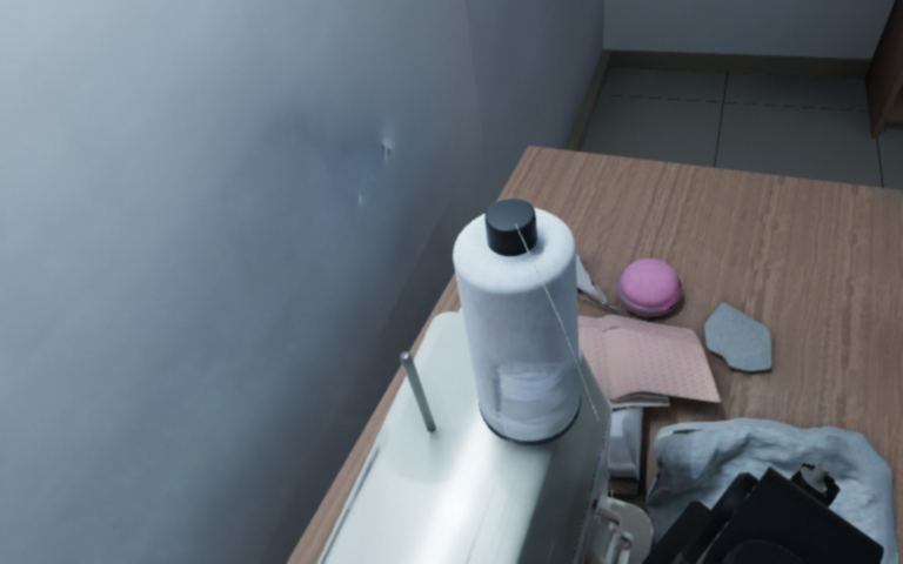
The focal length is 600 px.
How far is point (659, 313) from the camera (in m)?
0.631
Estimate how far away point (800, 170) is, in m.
1.812
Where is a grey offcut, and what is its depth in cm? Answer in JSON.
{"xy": [727, 327], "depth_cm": 61.1}
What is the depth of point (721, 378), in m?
0.586
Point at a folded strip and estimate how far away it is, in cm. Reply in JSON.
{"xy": [650, 402], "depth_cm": 54.4}
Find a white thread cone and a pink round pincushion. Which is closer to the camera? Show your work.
White thread cone: at (515, 373), depth ~ 24.3 cm
Pink round pincushion: at (654, 296), depth ~ 62.2 cm
Depths: 24.3 < 62.2
Closer to the camera: white thread cone
